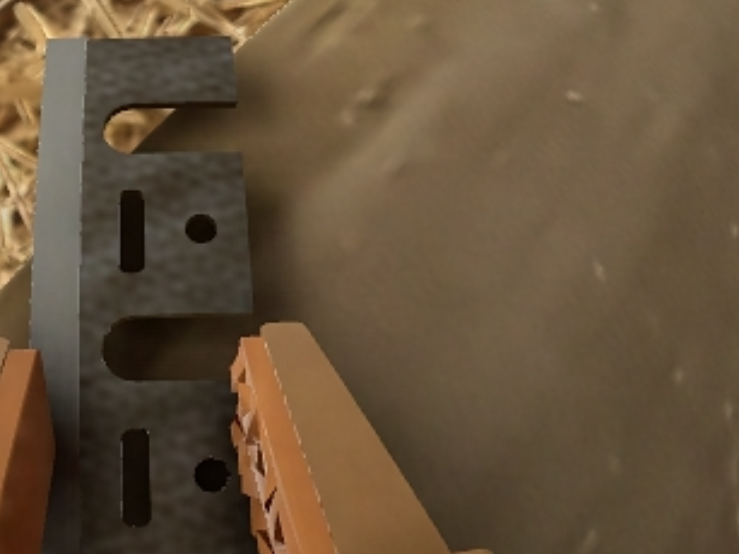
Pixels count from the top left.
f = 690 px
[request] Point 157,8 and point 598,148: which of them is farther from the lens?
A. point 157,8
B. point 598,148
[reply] A
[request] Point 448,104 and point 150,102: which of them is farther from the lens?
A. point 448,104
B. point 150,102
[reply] A
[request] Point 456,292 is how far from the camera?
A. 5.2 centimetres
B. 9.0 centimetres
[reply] B
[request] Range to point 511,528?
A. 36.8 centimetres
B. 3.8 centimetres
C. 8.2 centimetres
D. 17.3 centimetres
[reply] C
